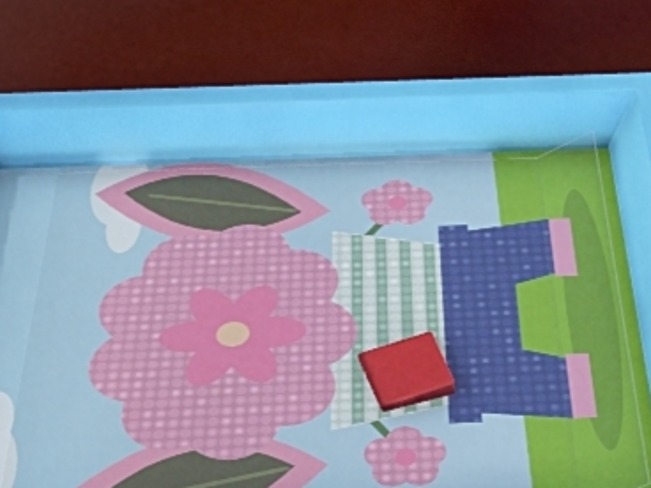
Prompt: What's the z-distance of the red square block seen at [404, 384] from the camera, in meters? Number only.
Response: 0.363

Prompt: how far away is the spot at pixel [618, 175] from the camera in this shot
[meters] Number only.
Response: 0.402

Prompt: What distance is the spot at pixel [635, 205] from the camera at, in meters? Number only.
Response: 0.389

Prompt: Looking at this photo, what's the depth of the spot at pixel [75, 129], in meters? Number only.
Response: 0.416

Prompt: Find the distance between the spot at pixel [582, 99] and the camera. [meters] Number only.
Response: 0.409

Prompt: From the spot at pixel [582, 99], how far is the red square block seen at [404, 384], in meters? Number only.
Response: 0.094

